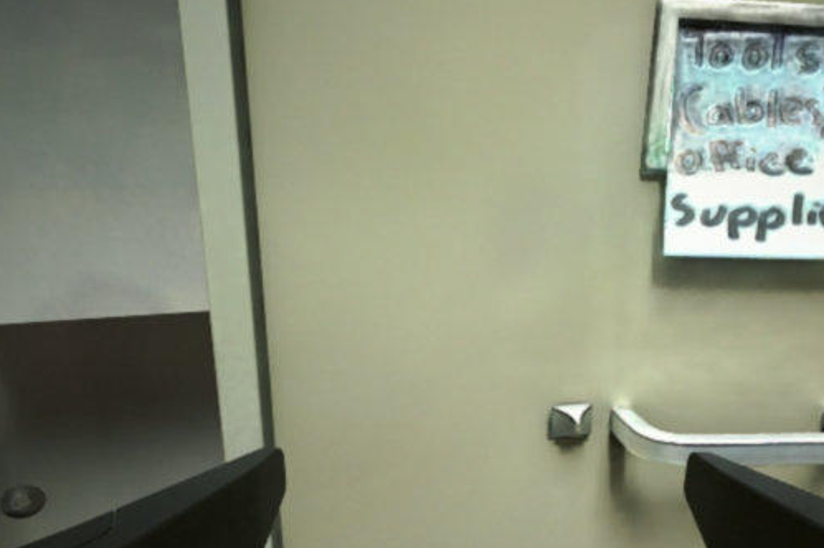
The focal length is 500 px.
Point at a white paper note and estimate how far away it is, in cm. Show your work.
Position in the image: (742, 175)
Edges: (770, 259), (786, 26)
Size in pixels = sqrt((786 - 770)**2 + (259 - 26)**2) = 234 px
True size ~ 7.6 cm
Depth = focal length * true size / size in pixels = 500 * 7.6 / 234 = 16.2 cm
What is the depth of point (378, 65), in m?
0.160
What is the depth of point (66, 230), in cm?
66.9
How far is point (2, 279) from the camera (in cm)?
64.6
